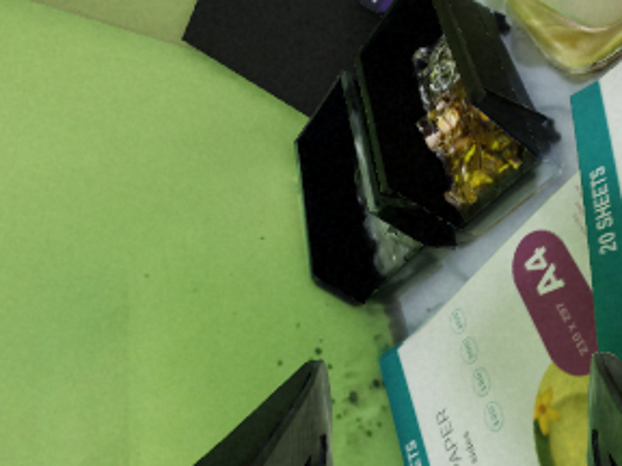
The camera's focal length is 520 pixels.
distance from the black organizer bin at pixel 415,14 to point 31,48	0.381 m
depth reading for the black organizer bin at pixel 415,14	0.465 m
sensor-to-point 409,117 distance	0.483 m
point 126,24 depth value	0.663 m
